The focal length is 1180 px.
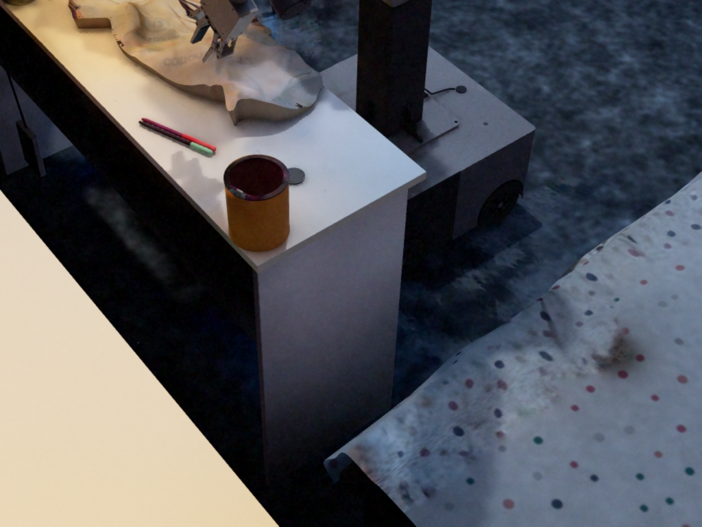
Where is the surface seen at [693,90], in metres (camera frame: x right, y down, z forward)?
(1.005, -0.506, 3.479)

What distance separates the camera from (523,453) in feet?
6.708

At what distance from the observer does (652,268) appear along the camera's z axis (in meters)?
2.363

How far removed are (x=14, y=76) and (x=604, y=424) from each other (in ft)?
5.139

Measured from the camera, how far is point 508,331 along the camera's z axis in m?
2.232

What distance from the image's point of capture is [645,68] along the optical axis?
3.546 m

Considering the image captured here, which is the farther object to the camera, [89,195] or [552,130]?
[552,130]

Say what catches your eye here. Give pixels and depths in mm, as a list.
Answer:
- orange pen cup (269, 226): 1965 mm

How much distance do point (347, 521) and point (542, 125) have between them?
1.385m

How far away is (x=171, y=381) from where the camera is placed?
8.971 feet

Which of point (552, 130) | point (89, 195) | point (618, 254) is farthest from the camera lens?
point (552, 130)

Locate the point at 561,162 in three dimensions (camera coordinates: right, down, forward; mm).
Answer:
(578, -276, 3259)

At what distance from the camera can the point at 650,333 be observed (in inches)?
87.51

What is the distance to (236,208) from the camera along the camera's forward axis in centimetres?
194.0

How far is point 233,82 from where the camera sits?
2204mm

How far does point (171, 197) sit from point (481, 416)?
71.7 cm

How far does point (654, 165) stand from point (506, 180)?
53.5 cm
